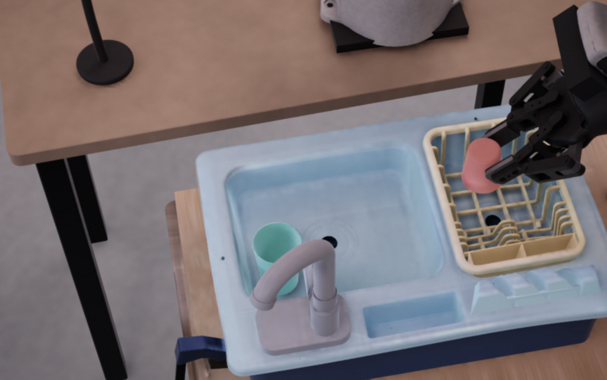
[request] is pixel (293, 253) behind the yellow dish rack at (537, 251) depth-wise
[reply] no
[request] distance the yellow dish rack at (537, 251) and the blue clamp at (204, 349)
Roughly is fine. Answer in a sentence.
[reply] The real-world distance between the yellow dish rack at (537, 251) and the blue clamp at (204, 349) is approximately 1 ft.
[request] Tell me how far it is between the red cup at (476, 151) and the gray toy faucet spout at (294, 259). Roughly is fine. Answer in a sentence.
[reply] The distance of the red cup at (476, 151) from the gray toy faucet spout at (294, 259) is about 1 ft.
